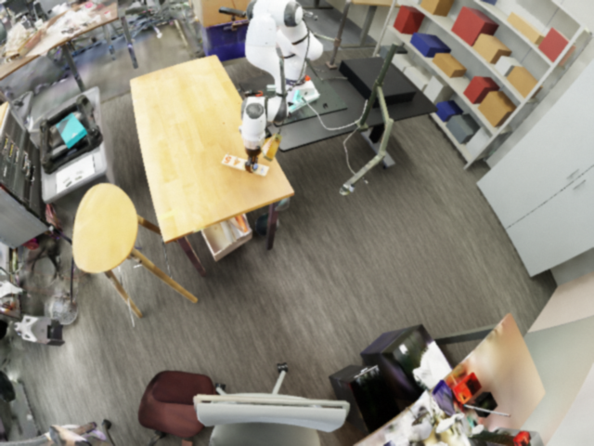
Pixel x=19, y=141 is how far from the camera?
4 ft
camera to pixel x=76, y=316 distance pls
5 ft
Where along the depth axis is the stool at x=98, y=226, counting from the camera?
3 ft
